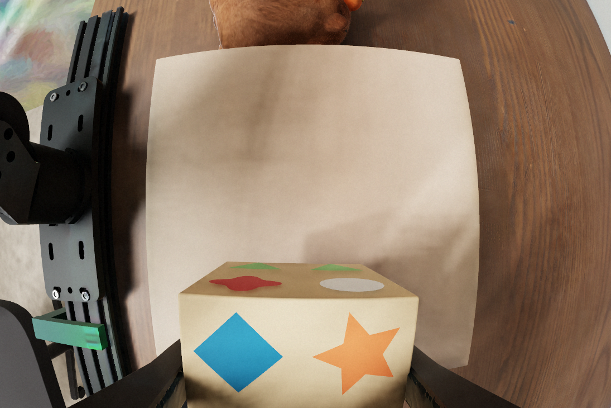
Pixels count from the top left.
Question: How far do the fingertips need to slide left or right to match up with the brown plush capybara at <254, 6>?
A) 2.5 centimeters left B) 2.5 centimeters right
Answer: A)

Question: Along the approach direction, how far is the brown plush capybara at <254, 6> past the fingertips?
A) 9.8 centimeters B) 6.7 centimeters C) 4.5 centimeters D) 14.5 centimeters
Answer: D)

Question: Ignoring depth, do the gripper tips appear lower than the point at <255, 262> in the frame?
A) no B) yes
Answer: B)

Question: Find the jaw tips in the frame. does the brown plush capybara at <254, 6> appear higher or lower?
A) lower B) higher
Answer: B)

